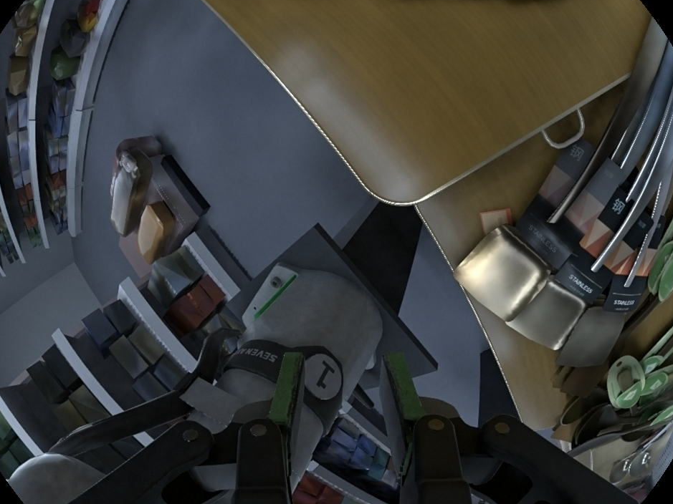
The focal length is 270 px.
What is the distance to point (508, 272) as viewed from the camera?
0.265 m

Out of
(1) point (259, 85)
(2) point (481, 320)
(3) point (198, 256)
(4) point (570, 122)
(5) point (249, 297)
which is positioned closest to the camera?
(4) point (570, 122)

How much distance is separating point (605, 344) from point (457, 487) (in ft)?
1.267

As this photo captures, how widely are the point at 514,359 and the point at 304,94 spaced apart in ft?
1.469

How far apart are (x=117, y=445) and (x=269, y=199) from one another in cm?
113.1

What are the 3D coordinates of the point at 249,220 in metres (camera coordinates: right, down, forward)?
(-0.370, -0.135, 1.117)

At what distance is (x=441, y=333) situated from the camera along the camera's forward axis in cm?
101.6

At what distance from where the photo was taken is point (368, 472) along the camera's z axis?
121.4 centimetres

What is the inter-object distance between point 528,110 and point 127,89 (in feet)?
5.880

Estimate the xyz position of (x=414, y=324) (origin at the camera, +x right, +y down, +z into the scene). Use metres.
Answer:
(0.314, 0.292, 1.046)

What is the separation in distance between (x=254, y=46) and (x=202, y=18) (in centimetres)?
102.2

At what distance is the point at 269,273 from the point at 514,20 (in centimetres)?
37.0

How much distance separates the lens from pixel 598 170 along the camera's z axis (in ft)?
0.518

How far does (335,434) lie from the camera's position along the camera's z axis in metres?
1.218

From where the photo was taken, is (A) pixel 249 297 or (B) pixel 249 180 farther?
(B) pixel 249 180

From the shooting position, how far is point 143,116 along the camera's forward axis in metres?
1.083

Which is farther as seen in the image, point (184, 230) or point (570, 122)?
point (184, 230)

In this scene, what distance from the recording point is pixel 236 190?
3.511 feet

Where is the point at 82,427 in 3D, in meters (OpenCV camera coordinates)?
(-0.216, 0.151, 0.126)

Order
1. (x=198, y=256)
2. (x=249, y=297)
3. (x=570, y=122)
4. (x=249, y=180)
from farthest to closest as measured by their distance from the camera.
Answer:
(x=198, y=256) > (x=249, y=180) > (x=249, y=297) > (x=570, y=122)

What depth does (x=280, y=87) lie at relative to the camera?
2.624 ft

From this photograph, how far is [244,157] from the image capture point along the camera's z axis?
0.983 metres

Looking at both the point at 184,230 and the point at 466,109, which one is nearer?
the point at 466,109
